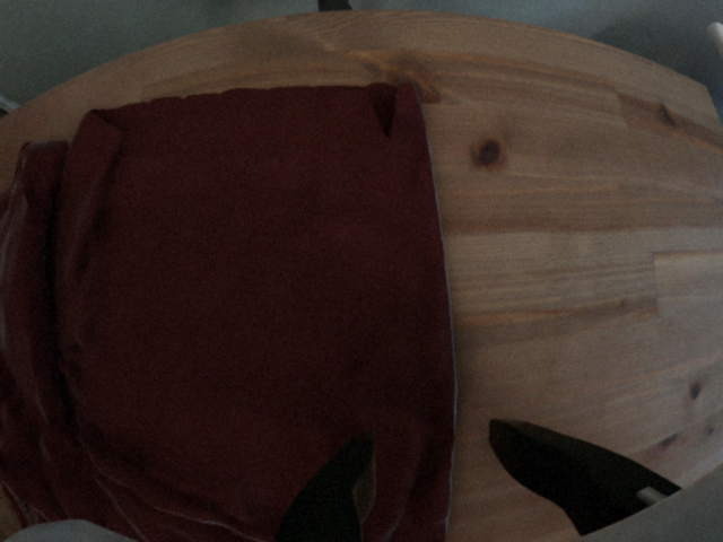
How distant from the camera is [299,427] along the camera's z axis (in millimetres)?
159

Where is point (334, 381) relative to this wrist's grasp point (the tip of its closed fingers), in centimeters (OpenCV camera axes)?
(-4.5, -2.3, 2.5)

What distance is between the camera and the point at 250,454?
15.7 cm

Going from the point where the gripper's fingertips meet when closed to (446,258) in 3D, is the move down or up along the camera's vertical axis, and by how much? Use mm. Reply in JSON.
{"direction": "up", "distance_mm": 84}

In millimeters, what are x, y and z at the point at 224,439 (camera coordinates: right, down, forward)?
(-74, 91, 158)

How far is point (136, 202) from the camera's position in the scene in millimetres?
170

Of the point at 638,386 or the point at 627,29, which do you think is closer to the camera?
the point at 638,386

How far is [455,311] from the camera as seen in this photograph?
0.168 meters

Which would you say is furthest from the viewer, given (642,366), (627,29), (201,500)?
(627,29)

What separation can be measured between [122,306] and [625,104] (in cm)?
37.1

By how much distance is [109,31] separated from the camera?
1.255ft

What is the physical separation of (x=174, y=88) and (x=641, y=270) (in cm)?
33.1

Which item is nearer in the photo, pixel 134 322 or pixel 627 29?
pixel 134 322

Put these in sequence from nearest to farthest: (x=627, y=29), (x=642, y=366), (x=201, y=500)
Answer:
(x=201, y=500), (x=642, y=366), (x=627, y=29)

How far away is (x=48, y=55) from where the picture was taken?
14.41 inches

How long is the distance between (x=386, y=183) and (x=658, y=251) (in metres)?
0.194

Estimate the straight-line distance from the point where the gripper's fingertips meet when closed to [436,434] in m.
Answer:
0.024

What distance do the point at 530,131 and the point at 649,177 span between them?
10.5 cm

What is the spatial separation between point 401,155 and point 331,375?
11.9 centimetres

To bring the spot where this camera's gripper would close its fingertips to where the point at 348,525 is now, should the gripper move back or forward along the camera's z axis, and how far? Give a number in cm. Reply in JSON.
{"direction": "back", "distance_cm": 7.2}

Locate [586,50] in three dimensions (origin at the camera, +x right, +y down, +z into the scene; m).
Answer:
(0.177, -0.174, 0.186)

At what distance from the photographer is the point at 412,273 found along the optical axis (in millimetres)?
166

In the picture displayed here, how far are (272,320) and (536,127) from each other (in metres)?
0.190

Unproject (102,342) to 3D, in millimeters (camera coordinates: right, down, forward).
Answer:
(-160, 44, 164)

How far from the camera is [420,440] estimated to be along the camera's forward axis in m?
0.157

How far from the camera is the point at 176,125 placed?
0.577ft
